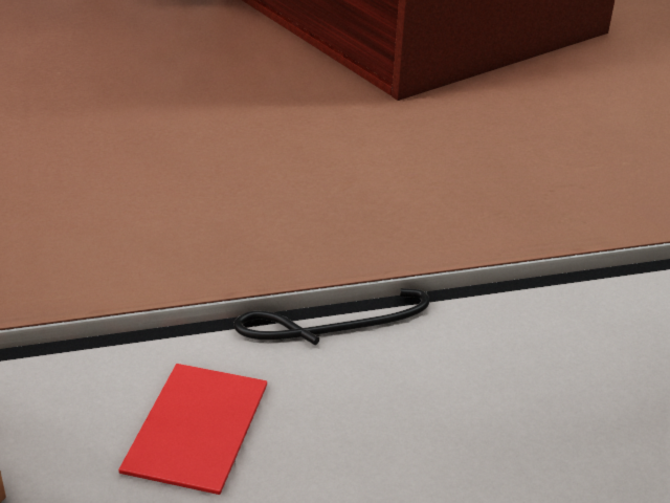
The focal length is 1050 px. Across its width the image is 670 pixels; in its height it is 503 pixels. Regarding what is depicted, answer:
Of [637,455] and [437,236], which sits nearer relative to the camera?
[637,455]

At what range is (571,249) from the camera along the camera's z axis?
2.705 ft

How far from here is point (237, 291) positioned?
0.766 metres

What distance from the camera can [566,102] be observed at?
1.027m

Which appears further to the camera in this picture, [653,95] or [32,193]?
[653,95]

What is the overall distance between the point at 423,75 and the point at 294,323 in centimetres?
36.6

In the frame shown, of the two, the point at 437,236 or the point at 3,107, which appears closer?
the point at 437,236

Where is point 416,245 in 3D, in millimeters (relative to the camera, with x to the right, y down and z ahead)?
(64, -5, 821)

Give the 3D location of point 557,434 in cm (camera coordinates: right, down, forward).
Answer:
(14.4, 11.8, 67.9)

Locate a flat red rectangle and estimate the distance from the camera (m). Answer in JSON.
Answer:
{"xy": [206, 443], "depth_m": 0.655}

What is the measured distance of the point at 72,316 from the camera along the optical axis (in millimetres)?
737

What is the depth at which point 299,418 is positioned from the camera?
0.682 m

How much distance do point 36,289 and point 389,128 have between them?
369 millimetres

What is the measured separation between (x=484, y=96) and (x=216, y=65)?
10.70 inches

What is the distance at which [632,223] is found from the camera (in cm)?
85.7

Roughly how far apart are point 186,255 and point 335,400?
0.181m

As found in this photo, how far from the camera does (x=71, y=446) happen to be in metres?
0.655

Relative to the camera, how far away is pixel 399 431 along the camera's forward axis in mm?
676
